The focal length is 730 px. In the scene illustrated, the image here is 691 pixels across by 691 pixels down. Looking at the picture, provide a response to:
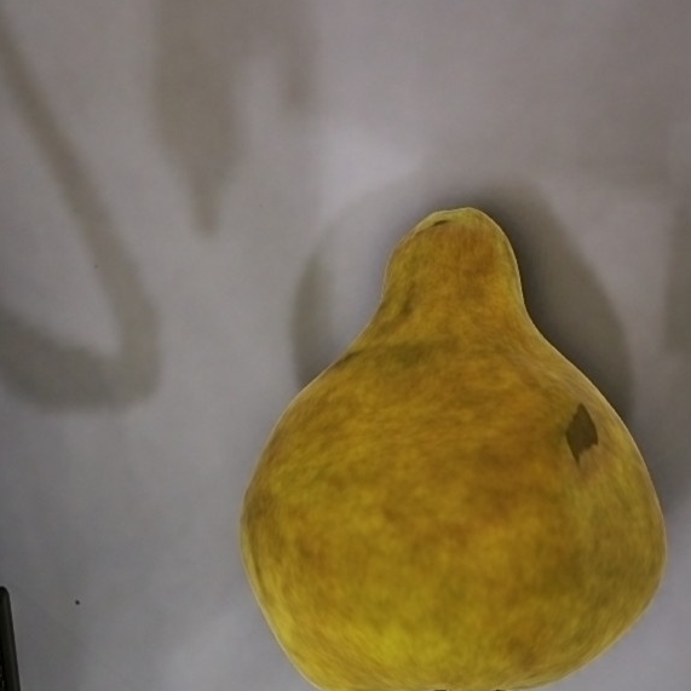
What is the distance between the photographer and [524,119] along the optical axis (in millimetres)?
161

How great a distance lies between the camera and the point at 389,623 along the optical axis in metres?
0.106

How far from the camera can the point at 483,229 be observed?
5.68 inches

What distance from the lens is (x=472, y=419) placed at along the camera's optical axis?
0.367 ft

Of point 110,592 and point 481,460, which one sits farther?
point 110,592

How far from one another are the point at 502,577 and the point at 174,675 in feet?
0.429

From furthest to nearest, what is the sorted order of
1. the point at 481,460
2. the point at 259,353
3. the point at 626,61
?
the point at 259,353
the point at 626,61
the point at 481,460

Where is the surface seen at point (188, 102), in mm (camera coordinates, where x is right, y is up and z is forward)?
(-40, 63, 187)

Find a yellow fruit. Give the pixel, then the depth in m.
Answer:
[474, 467], 0.106 m

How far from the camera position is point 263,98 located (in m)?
0.180

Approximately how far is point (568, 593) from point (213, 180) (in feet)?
0.427

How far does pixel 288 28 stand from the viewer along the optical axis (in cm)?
17.7

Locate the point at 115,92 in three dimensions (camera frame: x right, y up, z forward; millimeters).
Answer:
(-61, 67, 194)

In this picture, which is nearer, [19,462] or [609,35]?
[609,35]

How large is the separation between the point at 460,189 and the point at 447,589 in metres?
0.095

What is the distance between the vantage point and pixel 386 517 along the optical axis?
0.107m

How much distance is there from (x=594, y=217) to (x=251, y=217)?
82 millimetres

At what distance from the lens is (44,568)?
211 mm
